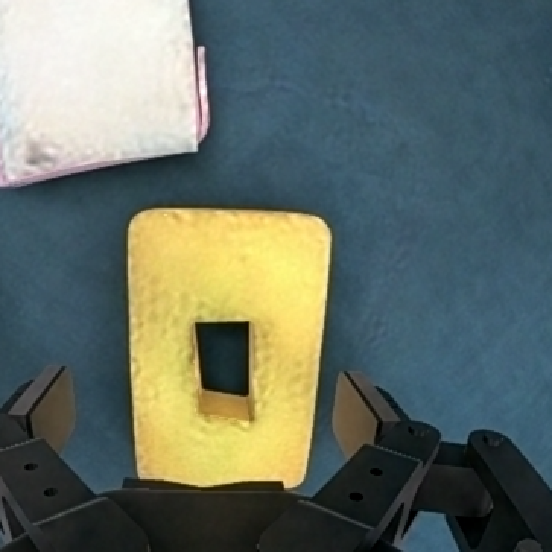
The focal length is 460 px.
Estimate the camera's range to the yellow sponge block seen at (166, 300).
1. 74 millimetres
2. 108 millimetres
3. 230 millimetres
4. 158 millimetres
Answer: 4
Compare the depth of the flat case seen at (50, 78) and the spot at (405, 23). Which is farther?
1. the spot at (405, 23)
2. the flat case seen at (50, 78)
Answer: 1
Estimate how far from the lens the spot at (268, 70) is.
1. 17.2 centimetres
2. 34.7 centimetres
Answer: 1
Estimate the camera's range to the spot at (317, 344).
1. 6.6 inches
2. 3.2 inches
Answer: 1
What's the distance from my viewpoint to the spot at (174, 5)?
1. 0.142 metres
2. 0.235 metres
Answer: 1
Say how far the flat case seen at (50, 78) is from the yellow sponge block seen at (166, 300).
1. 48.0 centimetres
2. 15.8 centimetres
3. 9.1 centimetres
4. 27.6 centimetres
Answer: 3
